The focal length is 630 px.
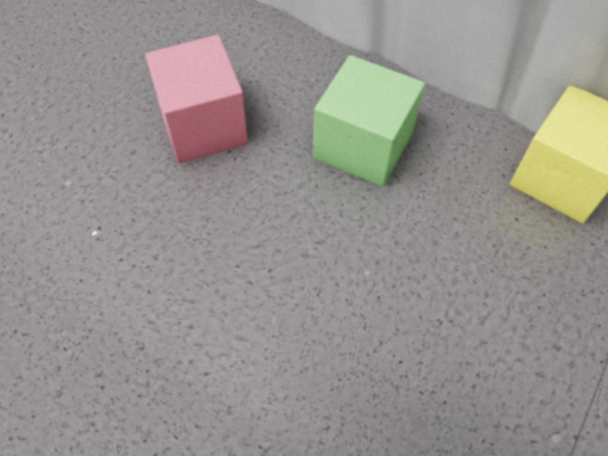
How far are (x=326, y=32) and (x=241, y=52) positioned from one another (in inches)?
2.75

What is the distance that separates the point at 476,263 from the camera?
1.319 feet

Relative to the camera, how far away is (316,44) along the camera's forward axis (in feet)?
1.629

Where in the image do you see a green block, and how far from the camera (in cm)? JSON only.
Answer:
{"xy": [356, 127], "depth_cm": 39.2}

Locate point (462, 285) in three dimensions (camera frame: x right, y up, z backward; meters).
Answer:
(0.098, -0.035, -0.394)

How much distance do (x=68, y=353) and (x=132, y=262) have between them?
0.220 ft

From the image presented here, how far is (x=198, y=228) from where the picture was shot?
1.353ft

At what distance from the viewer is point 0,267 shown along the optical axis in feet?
1.301

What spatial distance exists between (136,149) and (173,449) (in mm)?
209

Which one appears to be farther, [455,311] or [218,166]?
[218,166]

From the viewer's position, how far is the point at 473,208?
0.422 metres

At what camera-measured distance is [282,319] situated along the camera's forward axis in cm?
38.2

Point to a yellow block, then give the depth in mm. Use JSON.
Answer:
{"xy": [580, 174], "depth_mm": 386}

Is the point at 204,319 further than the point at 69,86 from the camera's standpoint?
No

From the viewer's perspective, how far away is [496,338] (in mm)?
378

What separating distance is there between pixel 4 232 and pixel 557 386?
35.5 cm

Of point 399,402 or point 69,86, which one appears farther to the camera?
point 69,86

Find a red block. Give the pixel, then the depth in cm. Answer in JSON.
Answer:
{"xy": [219, 125], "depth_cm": 41.9}

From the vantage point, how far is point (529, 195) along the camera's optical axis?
42.8 centimetres

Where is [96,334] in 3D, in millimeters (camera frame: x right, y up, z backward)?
(-125, -64, -375)
